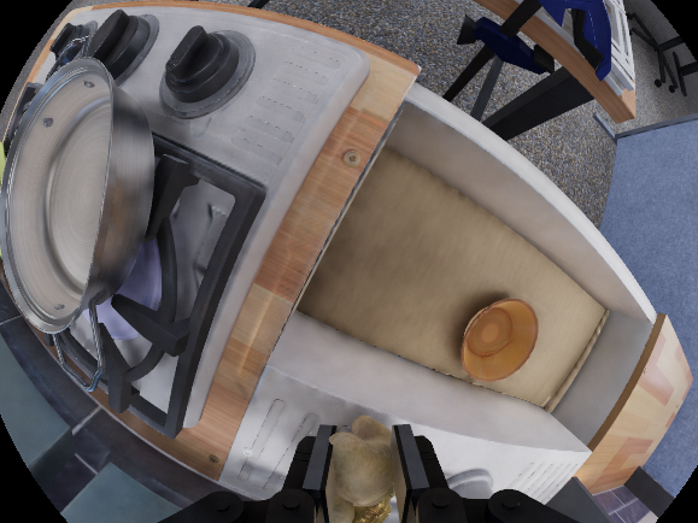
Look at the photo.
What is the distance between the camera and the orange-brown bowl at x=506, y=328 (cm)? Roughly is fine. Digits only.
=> 22
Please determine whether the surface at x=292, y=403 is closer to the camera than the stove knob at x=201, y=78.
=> no
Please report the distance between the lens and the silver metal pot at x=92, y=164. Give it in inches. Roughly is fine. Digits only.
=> 3
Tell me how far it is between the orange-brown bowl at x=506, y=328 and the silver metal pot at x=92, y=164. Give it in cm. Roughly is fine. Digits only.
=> 31
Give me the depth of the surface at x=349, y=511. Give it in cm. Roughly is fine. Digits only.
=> 7
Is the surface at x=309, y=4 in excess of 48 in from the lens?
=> no
